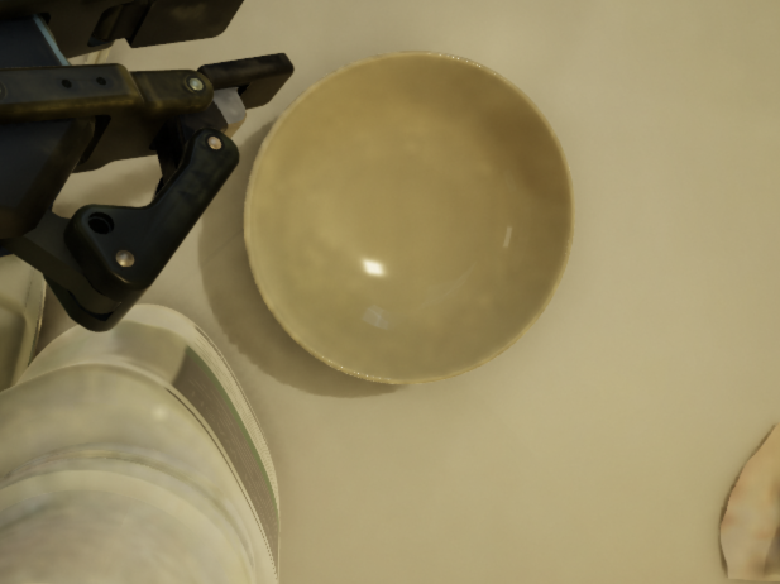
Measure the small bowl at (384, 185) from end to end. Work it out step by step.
Real span ≈ 14.0 cm
Endpoints: (409, 50), (409, 383)
Apparent span = 383 - 50 = 333 px
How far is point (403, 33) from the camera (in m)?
0.36
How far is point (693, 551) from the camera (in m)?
0.41
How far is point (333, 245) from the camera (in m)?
0.35
